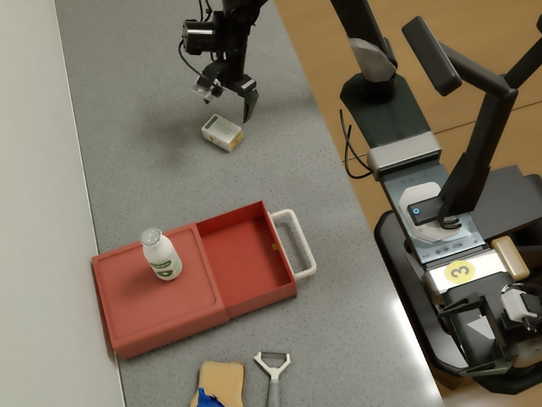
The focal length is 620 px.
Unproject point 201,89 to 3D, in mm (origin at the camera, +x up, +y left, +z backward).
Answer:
(221, 135, -1216)

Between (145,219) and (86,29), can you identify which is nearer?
(145,219)

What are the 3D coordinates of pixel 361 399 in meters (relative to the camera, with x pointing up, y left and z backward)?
(-0.350, -0.161, -1.110)

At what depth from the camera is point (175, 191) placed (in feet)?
4.463

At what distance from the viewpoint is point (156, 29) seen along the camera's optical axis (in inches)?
63.42

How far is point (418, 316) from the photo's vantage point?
1.674 metres

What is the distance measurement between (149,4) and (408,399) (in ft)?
3.876

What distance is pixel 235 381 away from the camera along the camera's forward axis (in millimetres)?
1122

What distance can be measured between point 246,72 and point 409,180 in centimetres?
47.6

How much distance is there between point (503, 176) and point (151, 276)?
0.812m

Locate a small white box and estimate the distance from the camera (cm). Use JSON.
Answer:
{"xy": [230, 138], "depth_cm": 137.5}

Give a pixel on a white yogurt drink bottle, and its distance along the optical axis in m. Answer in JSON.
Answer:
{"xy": [164, 258], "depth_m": 1.091}

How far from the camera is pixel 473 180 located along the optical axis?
1199mm

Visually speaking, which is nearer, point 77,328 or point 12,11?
point 77,328

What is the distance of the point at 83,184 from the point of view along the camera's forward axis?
136.9 cm

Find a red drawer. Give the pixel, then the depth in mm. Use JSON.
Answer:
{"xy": [234, 276], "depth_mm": 1239}

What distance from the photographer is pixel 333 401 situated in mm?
1112

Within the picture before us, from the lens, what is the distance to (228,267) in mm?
1249

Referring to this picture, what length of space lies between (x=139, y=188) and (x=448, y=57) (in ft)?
2.481

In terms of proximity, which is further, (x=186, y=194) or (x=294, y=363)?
(x=186, y=194)
